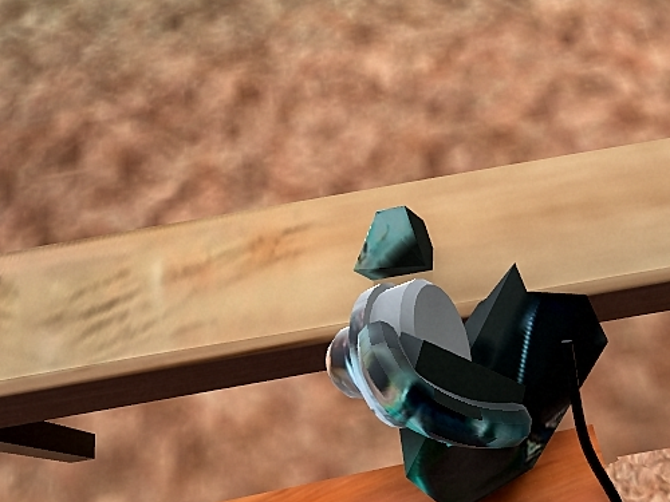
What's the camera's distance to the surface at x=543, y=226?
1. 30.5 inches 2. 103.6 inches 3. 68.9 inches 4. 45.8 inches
1. 30.5 inches
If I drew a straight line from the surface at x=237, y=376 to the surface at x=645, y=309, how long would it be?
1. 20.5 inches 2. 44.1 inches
1. 20.5 inches
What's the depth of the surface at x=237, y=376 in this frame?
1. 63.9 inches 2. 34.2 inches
2. 34.2 inches
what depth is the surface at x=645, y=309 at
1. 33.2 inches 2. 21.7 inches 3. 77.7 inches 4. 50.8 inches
1. 33.2 inches
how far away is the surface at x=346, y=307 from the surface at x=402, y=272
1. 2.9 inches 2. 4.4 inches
1. 2.9 inches
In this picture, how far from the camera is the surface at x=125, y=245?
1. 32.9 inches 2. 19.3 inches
1. 32.9 inches
